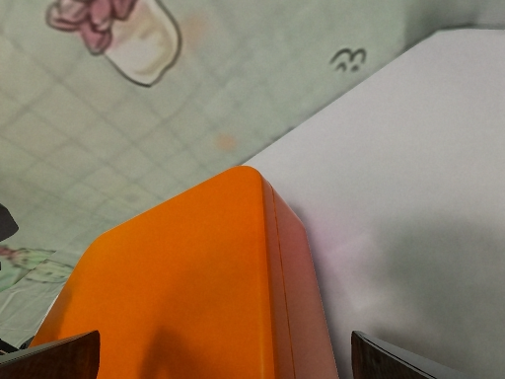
In gripper coordinates, the offset from the fingertips to the surface at (x=360, y=121) is 103 millimeters right, 114 millimeters up and 107 millimeters forward.
To be in line with the surface at (x=58, y=310), the fingertips should slide 124 millimeters left.
In the pointing direction, the distance still to close between the jaws and the surface at (x=58, y=310) is 77 millimeters.
In the pointing direction, the distance still to close between the jaws and the surface at (x=471, y=234) is 32 millimeters.
The off-center distance of the surface at (x=471, y=234) from the gripper centerline is 113 millimeters right.
In the end effector frame, the vertical misalignment between the approach axis and the surface at (x=471, y=234) is 30 millimeters up.
